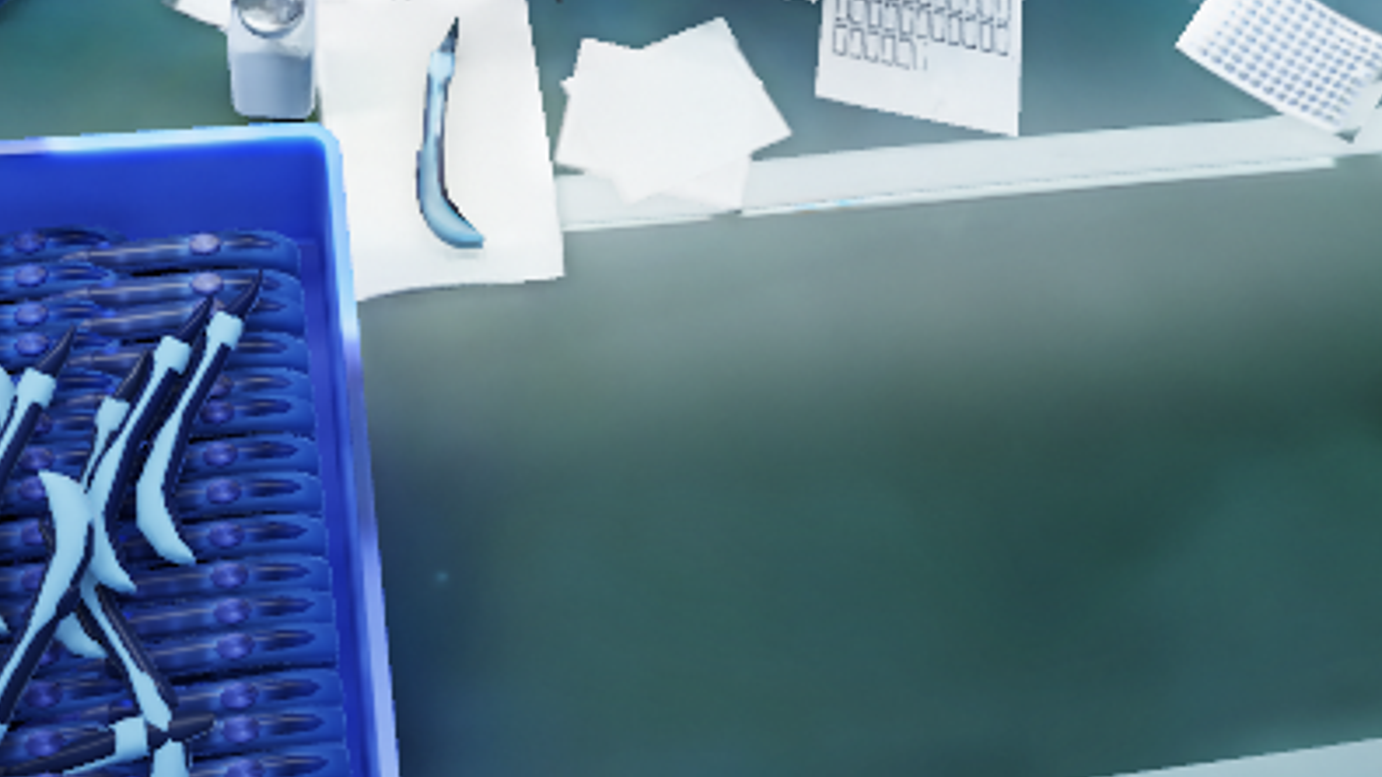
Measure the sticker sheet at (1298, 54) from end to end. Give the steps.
True span ~ 15.5 cm
Opposite edges: (1207, 2), (1377, 99)
Span in pixels = sqrt((1377 - 1207)**2 + (99 - 2)**2) = 196 px
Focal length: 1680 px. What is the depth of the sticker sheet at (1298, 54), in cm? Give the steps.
Depth = focal length * true span / span in pixels = 1680 * 15.5 / 196 = 132.9 cm
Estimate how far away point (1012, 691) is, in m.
1.166
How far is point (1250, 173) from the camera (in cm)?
136.1
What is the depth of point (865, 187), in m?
1.313
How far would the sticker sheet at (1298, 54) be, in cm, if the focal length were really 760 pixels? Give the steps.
Depth = focal length * true span / span in pixels = 760 * 15.5 / 196 = 60.1 cm
